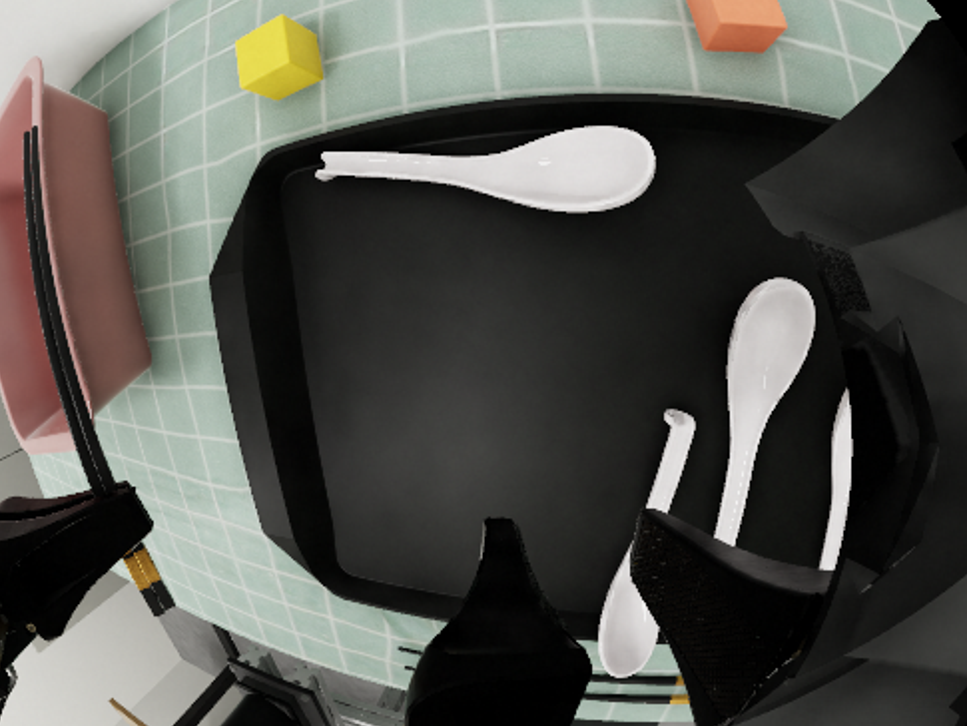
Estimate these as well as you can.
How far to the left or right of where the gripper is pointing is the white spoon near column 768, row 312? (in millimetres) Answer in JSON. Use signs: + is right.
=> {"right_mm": 101}
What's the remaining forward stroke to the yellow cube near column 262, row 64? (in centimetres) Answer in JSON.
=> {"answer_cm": 9.6}
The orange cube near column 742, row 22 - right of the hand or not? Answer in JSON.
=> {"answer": true}
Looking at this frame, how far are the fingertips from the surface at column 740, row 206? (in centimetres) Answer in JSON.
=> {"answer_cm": 16.1}
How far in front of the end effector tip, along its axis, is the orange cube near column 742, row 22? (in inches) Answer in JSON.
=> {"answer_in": 0.9}
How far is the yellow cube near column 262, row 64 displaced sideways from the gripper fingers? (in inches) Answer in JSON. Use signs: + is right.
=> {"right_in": -4.9}
